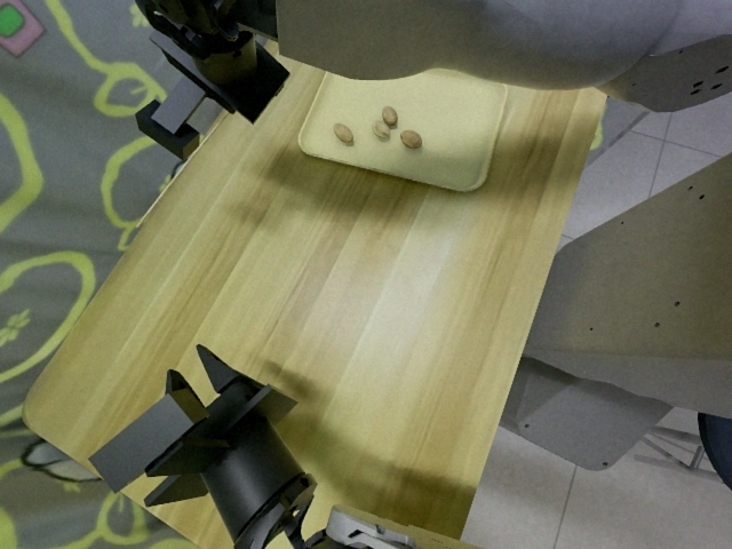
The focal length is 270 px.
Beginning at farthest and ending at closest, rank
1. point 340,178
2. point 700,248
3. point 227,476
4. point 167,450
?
point 340,178, point 700,248, point 227,476, point 167,450

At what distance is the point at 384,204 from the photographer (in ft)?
1.397

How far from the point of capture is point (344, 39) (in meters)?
0.178

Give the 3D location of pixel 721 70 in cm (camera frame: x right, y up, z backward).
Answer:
(31.7, 18.2, -24.5)

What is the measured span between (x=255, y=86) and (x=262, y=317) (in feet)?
0.924

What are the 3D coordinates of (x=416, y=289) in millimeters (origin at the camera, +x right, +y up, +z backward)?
(72, -22, -390)

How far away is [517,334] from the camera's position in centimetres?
36.5

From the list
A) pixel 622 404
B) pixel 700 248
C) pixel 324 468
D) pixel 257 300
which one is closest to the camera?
pixel 700 248

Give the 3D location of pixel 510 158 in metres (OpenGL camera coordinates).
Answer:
(0.226, 0.181, -0.428)

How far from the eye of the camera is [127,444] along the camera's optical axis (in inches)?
5.47

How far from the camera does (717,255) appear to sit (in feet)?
0.666

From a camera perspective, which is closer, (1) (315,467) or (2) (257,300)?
(1) (315,467)

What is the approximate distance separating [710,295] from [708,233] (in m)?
0.057

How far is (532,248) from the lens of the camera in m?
0.391

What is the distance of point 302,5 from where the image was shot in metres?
0.157

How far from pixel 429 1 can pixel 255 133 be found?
1.340ft

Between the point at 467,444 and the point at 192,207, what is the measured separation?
0.532 meters

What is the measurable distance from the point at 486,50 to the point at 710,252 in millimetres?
227

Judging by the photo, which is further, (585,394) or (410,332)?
(585,394)

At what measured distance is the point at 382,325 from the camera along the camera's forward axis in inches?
15.02

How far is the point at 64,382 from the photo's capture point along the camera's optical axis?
1.301 feet

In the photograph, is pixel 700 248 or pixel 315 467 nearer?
pixel 700 248

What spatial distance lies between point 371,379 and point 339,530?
192 mm
